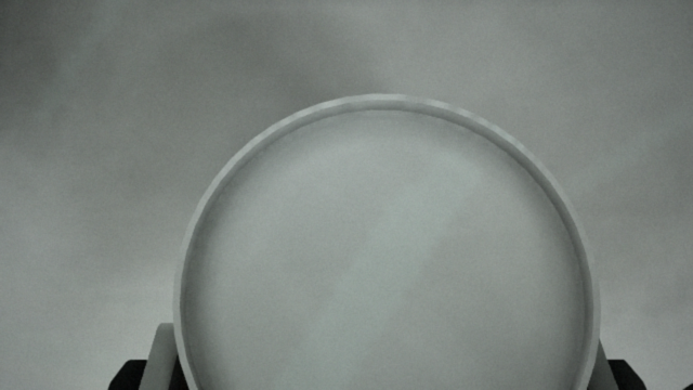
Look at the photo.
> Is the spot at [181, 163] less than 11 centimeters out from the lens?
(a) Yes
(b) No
(b) No
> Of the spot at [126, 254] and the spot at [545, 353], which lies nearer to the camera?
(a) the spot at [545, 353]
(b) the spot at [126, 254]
(a) the spot at [545, 353]
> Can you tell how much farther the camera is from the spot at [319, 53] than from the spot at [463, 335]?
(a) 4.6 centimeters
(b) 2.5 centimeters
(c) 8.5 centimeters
(c) 8.5 centimeters
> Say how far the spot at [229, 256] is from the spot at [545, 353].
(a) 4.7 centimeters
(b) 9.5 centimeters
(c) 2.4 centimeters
(a) 4.7 centimeters
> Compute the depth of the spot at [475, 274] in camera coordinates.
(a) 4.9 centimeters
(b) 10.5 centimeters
(b) 10.5 centimeters
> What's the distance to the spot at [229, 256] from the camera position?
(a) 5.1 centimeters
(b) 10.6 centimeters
(b) 10.6 centimeters
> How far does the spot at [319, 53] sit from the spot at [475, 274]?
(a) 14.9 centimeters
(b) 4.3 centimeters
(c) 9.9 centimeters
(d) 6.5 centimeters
(c) 9.9 centimeters
